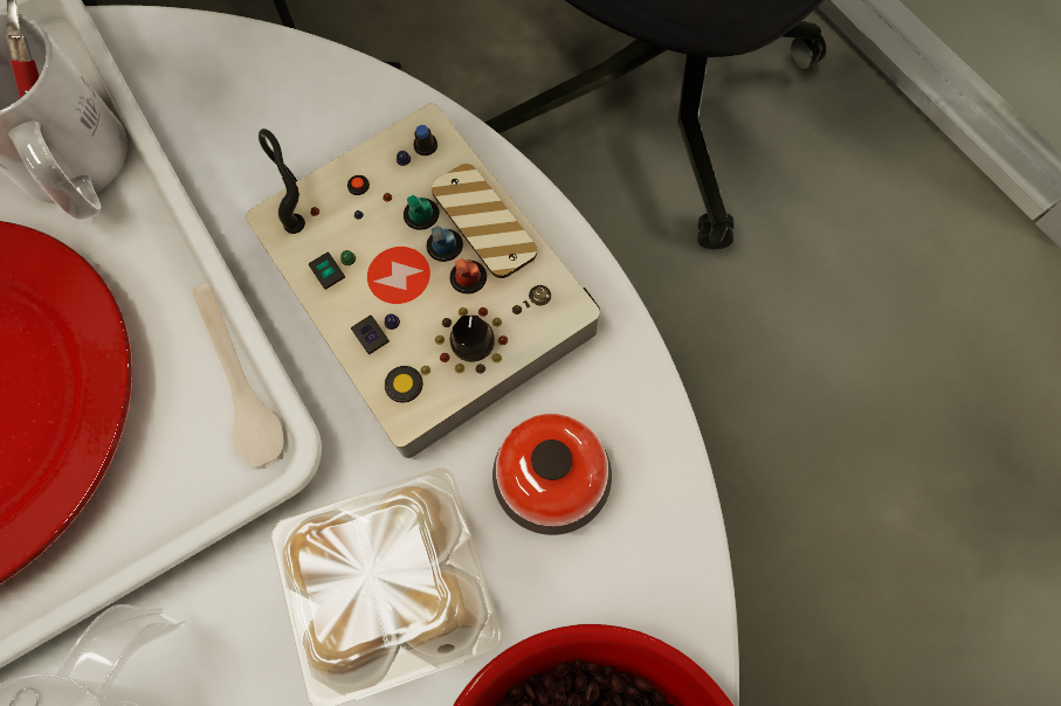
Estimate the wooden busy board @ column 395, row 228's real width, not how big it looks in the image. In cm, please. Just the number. 14.8
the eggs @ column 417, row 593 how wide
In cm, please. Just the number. 10.5
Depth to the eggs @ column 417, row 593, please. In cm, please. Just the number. 40.7
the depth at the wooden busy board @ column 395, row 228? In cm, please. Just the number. 52.1
